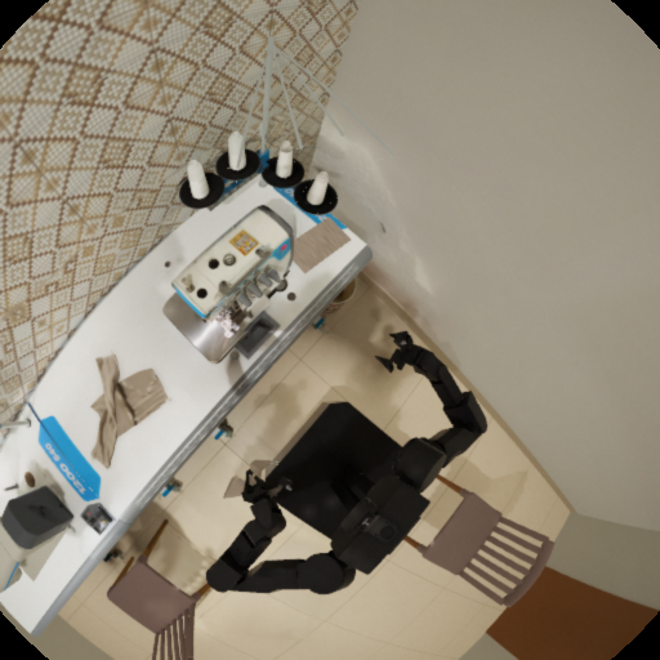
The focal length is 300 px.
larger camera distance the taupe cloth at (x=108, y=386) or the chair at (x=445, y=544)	chair
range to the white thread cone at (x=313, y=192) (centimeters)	75
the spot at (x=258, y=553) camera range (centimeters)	66
